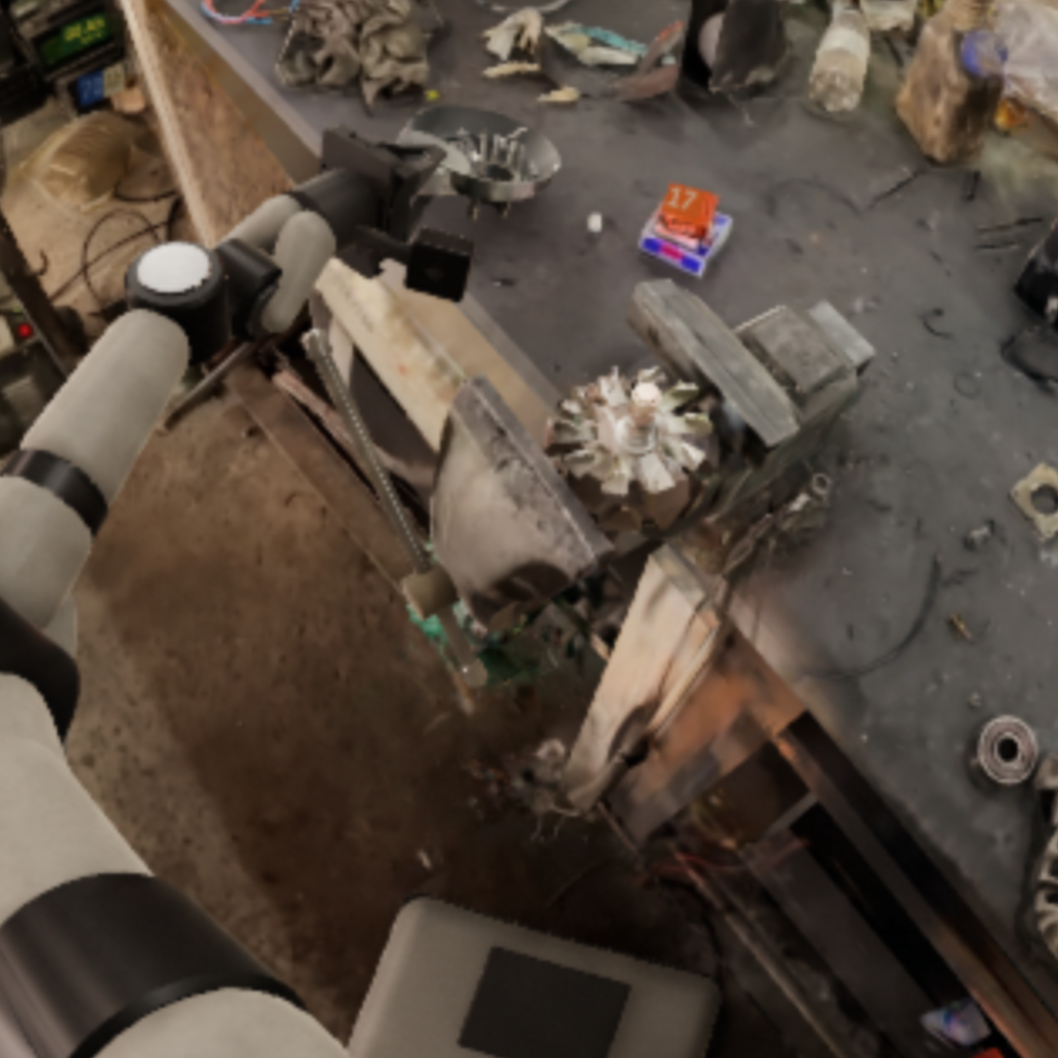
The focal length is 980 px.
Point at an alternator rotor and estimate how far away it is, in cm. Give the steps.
Location: (596, 438)
Edge pixels: (594, 383), (688, 515)
Size in the image = √((688 - 594)² + (515 - 383)²) = 162 px
True size ≈ 9.1 cm
Depth = focal length × true size / size in the image = 980 × 9.1 / 162 = 55.0 cm
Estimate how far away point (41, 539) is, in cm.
46.3
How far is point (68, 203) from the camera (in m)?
2.184
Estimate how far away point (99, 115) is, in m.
2.200
